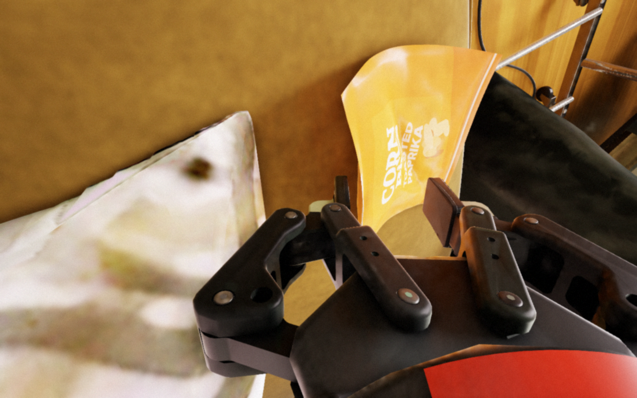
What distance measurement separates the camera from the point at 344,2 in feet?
0.496

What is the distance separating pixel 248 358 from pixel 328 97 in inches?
5.35

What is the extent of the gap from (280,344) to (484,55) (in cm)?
20.4

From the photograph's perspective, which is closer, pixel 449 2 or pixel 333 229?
pixel 333 229

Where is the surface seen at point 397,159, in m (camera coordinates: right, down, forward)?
(0.050, -0.025, 0.193)

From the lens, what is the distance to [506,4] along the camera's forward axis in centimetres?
78.1

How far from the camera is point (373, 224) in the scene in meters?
0.203

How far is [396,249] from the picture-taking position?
29.9 cm

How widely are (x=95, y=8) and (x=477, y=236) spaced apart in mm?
159

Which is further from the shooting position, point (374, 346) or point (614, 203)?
point (614, 203)

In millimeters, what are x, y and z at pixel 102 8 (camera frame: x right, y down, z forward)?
(-81, -71, 114)

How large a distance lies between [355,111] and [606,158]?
13.51 inches

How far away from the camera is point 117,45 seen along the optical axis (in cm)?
12.1

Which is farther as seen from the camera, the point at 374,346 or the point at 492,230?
the point at 492,230

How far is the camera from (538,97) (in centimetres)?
103.9

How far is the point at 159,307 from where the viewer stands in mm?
120

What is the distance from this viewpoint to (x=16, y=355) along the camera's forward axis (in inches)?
3.79
